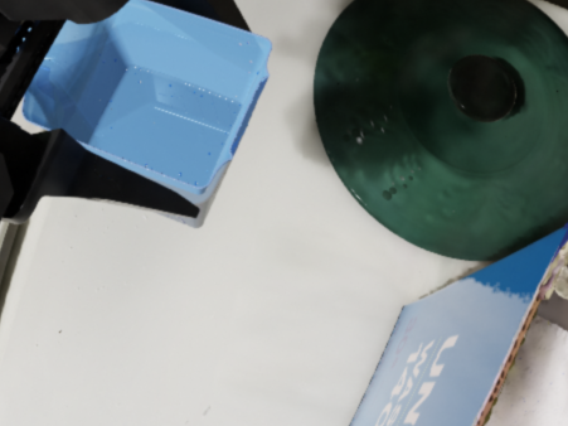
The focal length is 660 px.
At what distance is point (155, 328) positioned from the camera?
1.434 feet

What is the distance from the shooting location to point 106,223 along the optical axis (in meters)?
0.45

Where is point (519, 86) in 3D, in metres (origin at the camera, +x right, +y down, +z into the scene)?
(0.188, -0.103, 0.497)

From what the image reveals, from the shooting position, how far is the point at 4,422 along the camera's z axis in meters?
0.41

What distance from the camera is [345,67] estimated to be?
0.49m

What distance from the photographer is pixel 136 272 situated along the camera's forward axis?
44.5 centimetres

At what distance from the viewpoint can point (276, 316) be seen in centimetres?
44.6

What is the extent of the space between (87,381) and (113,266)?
3.22 inches

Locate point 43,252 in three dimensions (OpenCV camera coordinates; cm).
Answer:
(-17.3, 2.7, 45.1)

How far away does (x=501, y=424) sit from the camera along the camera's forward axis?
1.129 ft

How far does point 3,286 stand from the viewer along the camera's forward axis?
0.48 meters

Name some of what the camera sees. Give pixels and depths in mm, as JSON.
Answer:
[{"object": "green round lid", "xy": [425, 154], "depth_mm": 469}]
